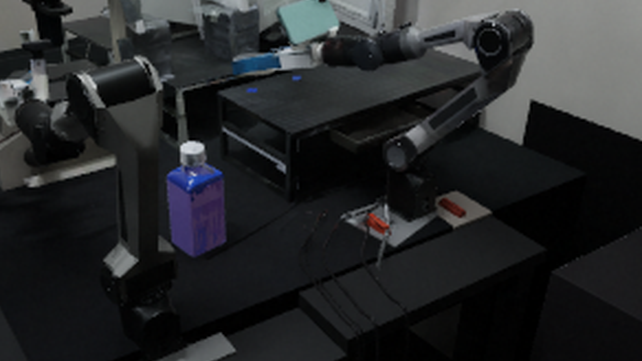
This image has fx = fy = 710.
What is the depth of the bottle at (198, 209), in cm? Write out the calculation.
True size ≈ 9.1 cm
Endpoints: (169, 211), (224, 209)
Apparent size = √((224 − 169)² + (211 − 209)²) = 55 px
Distance from the camera = focal length × true size ÷ apparent size = 710 × 9.1 ÷ 55 = 117.5 cm
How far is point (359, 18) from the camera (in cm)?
173.6
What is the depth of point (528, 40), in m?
1.135
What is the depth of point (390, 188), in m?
1.338
